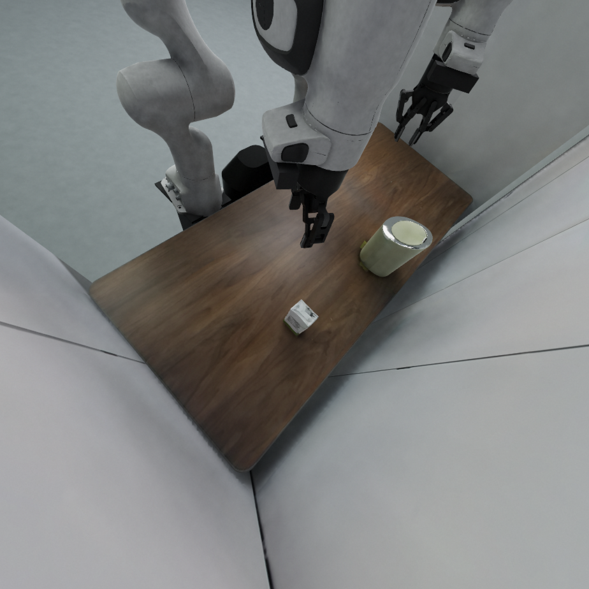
### Estimate how far from the lens the cream colored bin seen at (x=383, y=256) is. Measure in cm. Leave out the unit.
71.0

### The spot at (x=323, y=122) or the spot at (x=119, y=239), which one's closer?
spot at (x=323, y=122)

### Tell me the distance from the camera to the spot at (x=154, y=363). Measure in cm. Leave out the unit.
53.4

